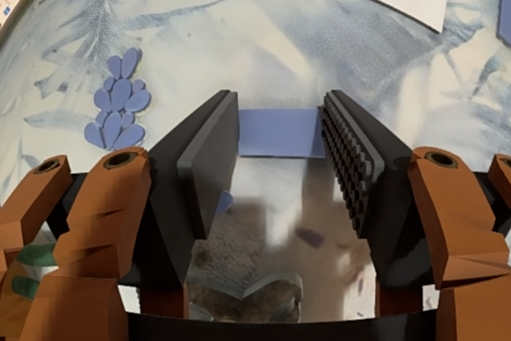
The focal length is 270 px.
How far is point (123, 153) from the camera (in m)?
0.04
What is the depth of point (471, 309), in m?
0.02
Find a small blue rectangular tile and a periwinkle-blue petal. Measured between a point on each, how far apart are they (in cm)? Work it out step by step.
Small blue rectangular tile: pixel (262, 129), depth ≈ 10.9 cm
Periwinkle-blue petal: pixel (110, 127), depth ≈ 10.9 cm
Gap across the image ≈ 7.7 cm
Depth gap = 10.9 − 10.9 = 0.0 cm
Distance = √(gap across the image² + depth gap²) = √(7.7² + 0.0²) = 7.7 cm
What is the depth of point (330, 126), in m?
0.09
